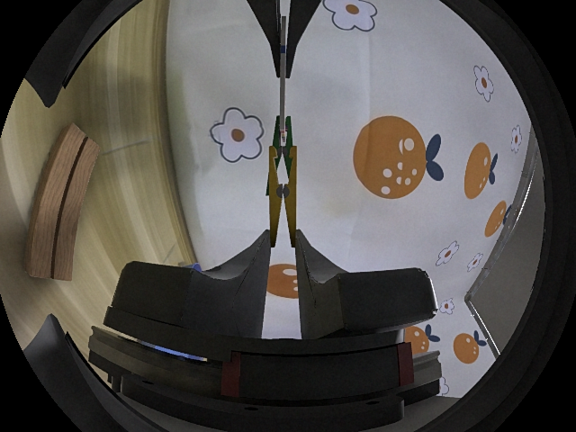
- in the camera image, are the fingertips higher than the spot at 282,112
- No.
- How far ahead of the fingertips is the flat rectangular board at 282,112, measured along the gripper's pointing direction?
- Around 30 mm forward.
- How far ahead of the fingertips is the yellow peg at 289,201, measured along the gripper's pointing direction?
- Around 11 mm forward.
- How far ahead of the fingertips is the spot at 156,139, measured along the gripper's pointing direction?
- Around 190 mm forward.
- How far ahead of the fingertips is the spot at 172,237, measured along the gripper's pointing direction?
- Around 99 mm forward.
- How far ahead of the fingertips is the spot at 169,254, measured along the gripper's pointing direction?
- Around 66 mm forward.
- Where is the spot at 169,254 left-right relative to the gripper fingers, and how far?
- 221 mm to the left or so.
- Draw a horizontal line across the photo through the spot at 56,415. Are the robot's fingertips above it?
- Yes.
